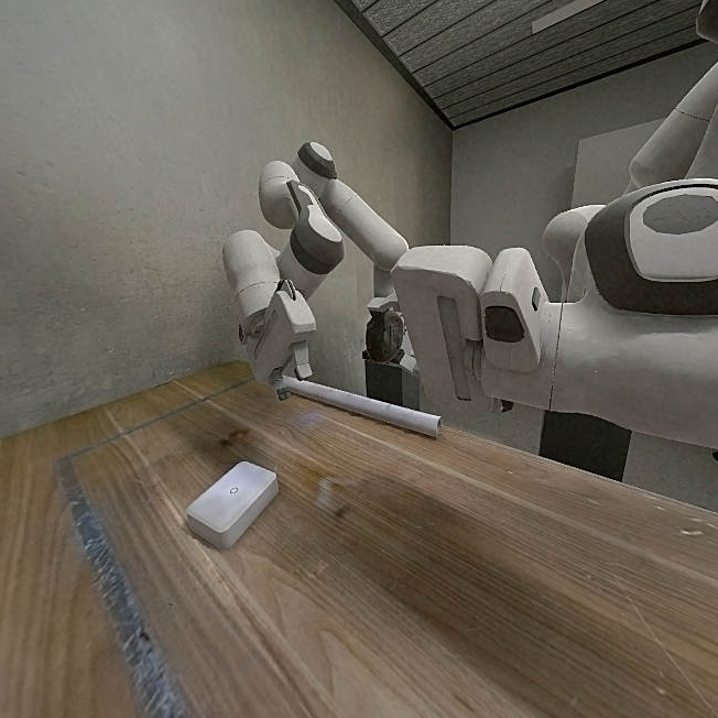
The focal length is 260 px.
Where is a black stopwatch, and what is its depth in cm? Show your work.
Location: (381, 329)
Edge pixels: (385, 314), (385, 363)
Size in pixels = 363 - 314 = 49 px
Actual size ≈ 5.6 cm
Depth = focal length · actual size / size in pixels = 260 · 5.6 / 49 = 29.7 cm
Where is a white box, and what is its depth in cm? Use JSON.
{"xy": [226, 508], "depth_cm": 33.8}
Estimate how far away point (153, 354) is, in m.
0.79
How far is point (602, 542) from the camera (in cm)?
29.6
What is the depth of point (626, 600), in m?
0.25
